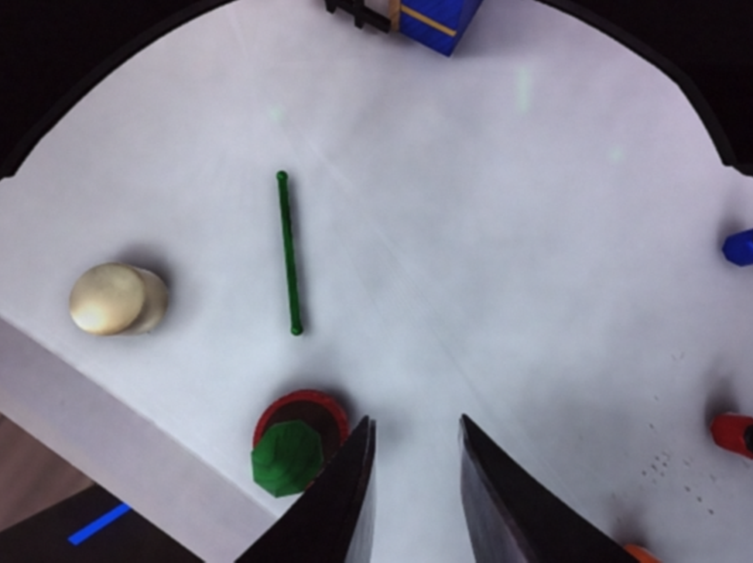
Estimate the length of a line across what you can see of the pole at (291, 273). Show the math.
Real size ≈ 7.7 cm
Endpoints: (282, 170), (297, 335)
Size in the image = √((297 − 282)² + (335 − 170)²) = 166 px
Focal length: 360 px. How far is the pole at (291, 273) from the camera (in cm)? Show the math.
Distance from the camera = focal length × real size / size in the image = 360 × 7.7 / 166 = 16.7 cm
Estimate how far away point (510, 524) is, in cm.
6.1
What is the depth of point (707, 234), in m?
0.180
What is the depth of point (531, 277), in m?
0.172
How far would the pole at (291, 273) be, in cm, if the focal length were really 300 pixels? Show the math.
Distance from the camera = focal length × real size / size in the image = 300 × 7.7 / 166 = 13.9 cm
